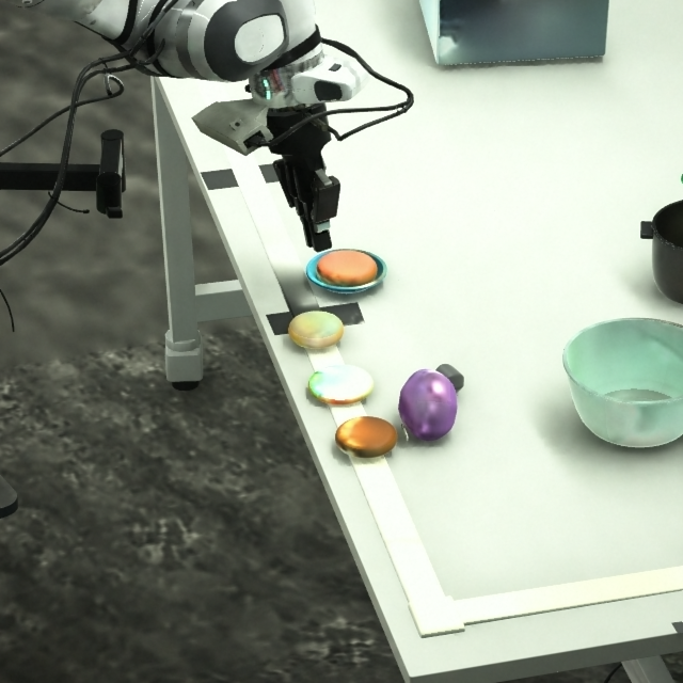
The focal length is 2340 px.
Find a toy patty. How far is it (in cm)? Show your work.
Pixel: (361, 429)
Edge pixels: (335, 437), (396, 437)
Apparent size = 396 - 335 = 61 px
Actual size ≈ 6.4 cm
Depth = focal length * actual size / apparent size = 2340 * 6.4 / 61 = 245.5 cm
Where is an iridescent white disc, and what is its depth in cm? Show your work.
Pixel: (342, 382)
Edge pixels: (308, 384), (373, 384)
Apparent size = 373 - 308 = 65 px
Actual size ≈ 7.0 cm
Depth = focal length * actual size / apparent size = 2340 * 7.0 / 65 = 252.0 cm
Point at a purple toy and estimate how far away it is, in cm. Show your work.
Pixel: (433, 400)
Edge pixels: (427, 369), (427, 440)
Apparent size = 440 - 369 = 71 px
Actual size ≈ 7.5 cm
Depth = focal length * actual size / apparent size = 2340 * 7.5 / 71 = 247.2 cm
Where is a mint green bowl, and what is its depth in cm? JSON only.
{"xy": [621, 374], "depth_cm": 252.5}
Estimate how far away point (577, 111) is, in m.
3.112
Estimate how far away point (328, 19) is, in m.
3.375
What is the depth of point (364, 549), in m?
2.305
